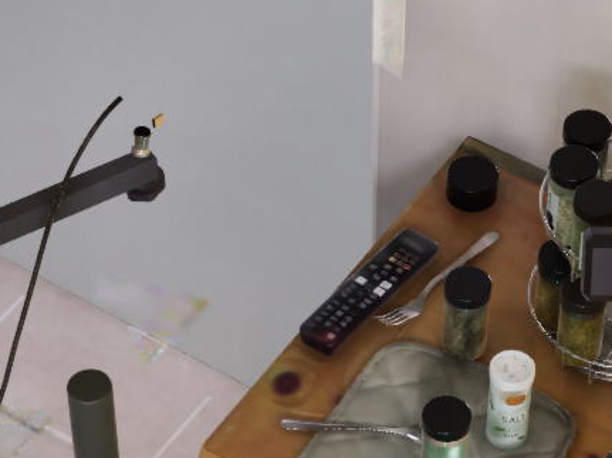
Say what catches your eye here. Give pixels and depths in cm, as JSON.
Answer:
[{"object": "white salt shaker", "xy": [507, 379], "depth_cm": 247.7}, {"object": "fork", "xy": [418, 305], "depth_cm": 266.4}, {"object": "black remote control", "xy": [382, 270], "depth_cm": 266.9}]

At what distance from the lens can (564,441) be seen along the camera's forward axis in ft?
8.361

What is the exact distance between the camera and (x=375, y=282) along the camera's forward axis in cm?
265.7

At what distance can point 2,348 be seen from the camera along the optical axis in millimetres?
3778

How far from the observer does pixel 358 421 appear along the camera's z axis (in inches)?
100.87

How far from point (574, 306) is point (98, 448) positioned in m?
0.800

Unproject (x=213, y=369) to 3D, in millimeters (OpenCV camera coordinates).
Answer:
(-125, 191, 3754)

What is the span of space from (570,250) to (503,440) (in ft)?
0.623

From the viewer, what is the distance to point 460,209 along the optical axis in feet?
9.029

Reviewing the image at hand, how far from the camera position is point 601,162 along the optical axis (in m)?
2.516

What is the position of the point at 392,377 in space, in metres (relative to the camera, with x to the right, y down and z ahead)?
(0.081, 0.140, 2.599)

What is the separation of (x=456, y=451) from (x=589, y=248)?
0.236 meters

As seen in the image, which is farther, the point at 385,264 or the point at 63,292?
the point at 63,292

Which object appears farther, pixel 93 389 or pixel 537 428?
pixel 537 428

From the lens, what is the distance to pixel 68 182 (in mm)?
2333

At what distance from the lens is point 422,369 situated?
2.606 m

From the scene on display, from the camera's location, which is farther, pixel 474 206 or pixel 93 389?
pixel 474 206

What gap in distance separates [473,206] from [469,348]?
19.6cm
